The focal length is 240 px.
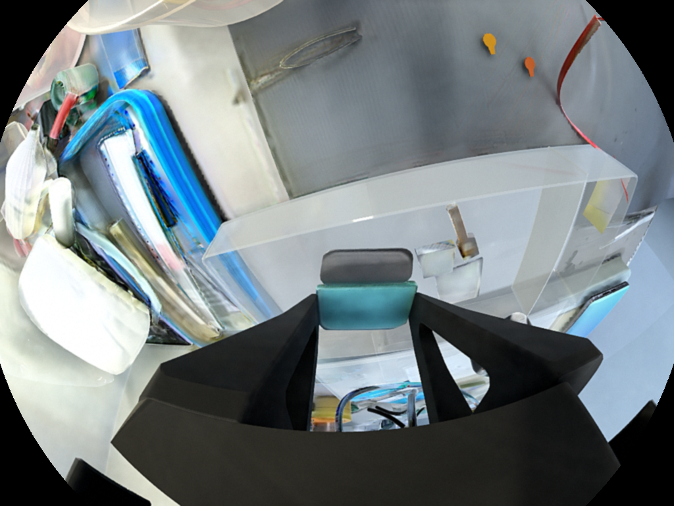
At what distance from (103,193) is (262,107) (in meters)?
0.106

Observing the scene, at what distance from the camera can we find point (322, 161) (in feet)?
0.296

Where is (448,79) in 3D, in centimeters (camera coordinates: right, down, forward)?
(4.0, -6.2, 6.6)

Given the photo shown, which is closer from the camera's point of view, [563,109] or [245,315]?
[563,109]

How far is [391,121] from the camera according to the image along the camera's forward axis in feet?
0.258

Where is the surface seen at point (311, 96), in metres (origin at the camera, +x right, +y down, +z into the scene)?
(-0.009, -0.054, 0.073)

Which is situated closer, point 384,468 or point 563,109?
point 384,468

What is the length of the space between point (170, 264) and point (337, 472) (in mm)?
145

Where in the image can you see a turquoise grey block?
[362,279]

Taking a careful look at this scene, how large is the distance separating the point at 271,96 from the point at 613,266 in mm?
302

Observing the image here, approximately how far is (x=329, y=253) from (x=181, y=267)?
9.3cm

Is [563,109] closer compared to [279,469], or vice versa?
[279,469]

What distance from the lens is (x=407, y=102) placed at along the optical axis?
73 mm

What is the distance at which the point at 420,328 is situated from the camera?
91mm

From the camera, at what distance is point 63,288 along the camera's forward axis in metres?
0.077

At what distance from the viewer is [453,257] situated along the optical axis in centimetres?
11.3

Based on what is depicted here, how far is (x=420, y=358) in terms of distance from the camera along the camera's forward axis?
0.285 feet

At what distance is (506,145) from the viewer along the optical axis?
8.1cm
